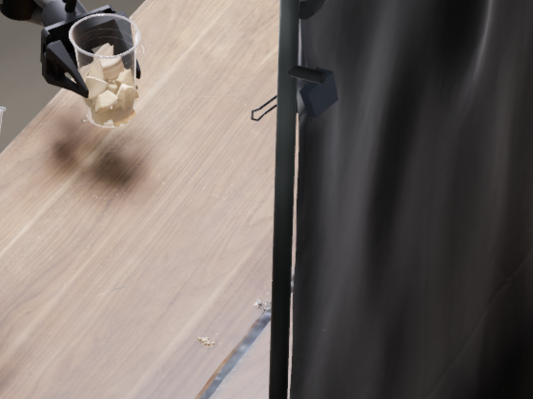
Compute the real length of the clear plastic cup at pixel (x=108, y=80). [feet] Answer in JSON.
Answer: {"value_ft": 0.5}
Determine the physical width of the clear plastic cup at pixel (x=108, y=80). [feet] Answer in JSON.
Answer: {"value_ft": 0.2}
